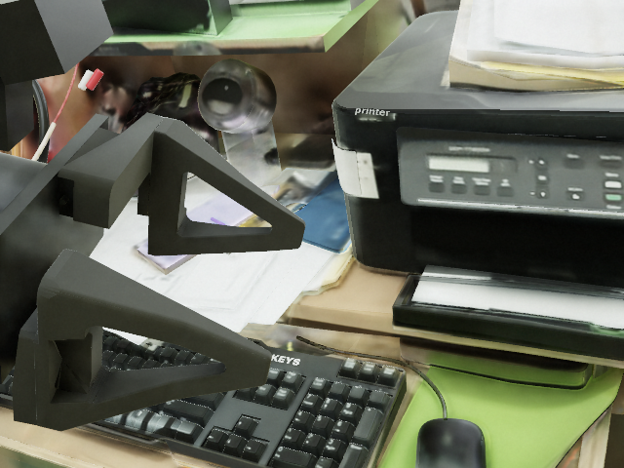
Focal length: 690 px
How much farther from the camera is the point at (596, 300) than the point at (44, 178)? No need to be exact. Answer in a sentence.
The gap is 13in.
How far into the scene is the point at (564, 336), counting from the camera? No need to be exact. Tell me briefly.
22in.
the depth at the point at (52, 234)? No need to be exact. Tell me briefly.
About 11in.
